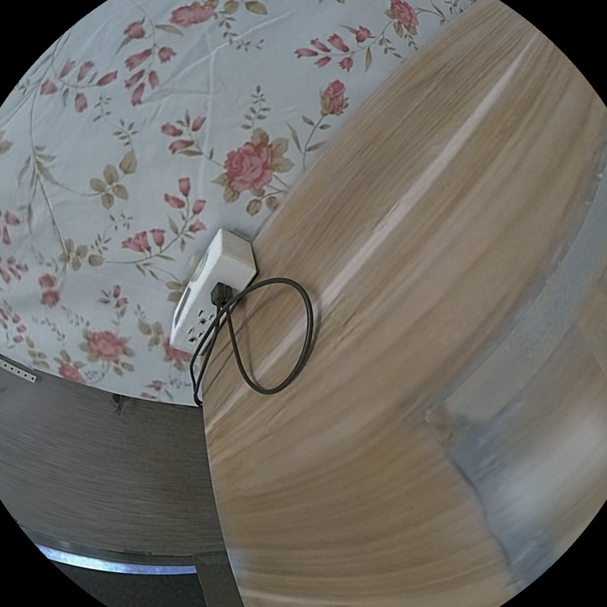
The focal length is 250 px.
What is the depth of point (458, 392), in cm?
7.7
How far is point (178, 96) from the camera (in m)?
0.161
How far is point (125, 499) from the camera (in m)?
0.699
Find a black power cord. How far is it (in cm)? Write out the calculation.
Pixel: (238, 297)
Endpoints: (250, 386), (253, 284)
Apparent size = √((253 - 250)² + (386 - 284)²) = 102 px
Real size ≈ 7.6 cm
Depth = focal length · real size / apparent size = 250 · 7.6 / 102 = 18.6 cm
